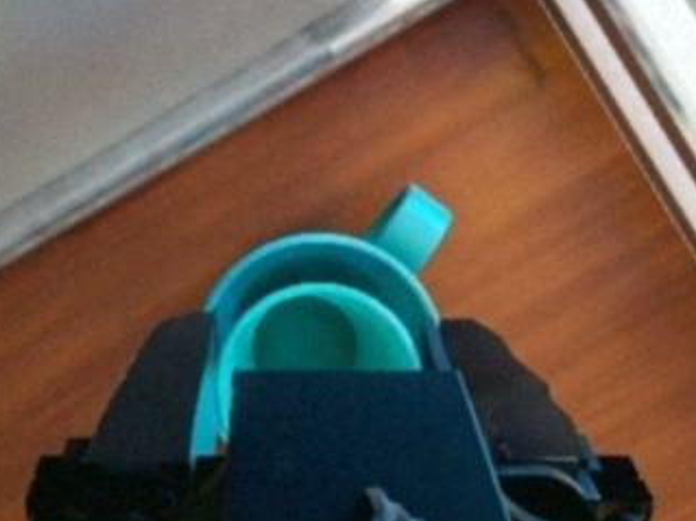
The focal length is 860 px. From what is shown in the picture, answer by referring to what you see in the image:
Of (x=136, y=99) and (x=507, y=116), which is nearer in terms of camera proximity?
(x=136, y=99)

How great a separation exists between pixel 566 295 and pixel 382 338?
7.9 centimetres

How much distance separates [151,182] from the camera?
23.8 cm

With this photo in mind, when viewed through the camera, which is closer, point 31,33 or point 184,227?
point 31,33

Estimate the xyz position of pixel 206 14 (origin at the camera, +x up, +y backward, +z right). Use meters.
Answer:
(0.039, -0.134, -0.023)

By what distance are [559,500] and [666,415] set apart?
0.14 meters

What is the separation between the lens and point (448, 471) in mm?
90

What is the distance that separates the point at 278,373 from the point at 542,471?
0.148 feet

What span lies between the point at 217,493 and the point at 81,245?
144 mm

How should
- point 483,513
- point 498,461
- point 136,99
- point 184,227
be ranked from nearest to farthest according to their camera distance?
point 483,513
point 498,461
point 136,99
point 184,227

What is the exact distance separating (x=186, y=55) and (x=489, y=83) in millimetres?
114

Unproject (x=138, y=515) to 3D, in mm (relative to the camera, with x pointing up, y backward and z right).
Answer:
(-39, -130, -32)

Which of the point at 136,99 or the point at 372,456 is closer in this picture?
the point at 372,456

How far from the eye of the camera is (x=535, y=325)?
24.9 centimetres

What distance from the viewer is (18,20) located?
0.296ft

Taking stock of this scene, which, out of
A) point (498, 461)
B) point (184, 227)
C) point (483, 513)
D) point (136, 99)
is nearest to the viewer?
point (483, 513)

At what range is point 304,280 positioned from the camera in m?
0.24

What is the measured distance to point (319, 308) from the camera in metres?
0.22

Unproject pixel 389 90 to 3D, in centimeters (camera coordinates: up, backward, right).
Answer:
(4.8, -24.1, 1.2)

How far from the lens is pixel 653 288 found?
251 millimetres

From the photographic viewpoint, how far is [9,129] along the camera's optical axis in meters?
0.13

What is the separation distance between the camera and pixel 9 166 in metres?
0.16
